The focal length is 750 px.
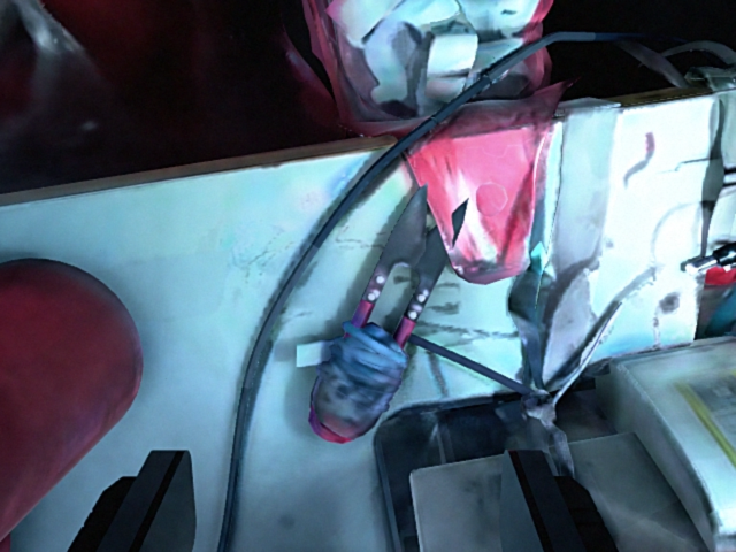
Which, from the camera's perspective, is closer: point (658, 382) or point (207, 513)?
point (658, 382)

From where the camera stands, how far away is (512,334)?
0.324m

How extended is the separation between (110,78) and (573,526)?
1.310 ft

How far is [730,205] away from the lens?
0.983 feet

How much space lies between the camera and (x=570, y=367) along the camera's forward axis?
0.328m

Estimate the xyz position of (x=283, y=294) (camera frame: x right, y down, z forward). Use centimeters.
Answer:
(-3.5, 0.8, 31.3)

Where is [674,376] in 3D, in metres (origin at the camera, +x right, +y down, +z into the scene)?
(0.121, 0.040, 0.298)

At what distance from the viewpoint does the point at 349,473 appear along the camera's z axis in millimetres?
342

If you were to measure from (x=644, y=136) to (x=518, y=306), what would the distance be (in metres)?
0.085

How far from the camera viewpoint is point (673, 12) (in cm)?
98.4

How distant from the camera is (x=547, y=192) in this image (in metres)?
0.306

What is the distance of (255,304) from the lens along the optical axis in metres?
0.319

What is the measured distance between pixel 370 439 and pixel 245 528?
0.074 m

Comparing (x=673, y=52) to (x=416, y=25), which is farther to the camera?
(x=673, y=52)

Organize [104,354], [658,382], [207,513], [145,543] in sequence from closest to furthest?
[145,543], [104,354], [658,382], [207,513]

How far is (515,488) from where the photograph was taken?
0.447 ft

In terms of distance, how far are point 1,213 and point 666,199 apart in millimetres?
271
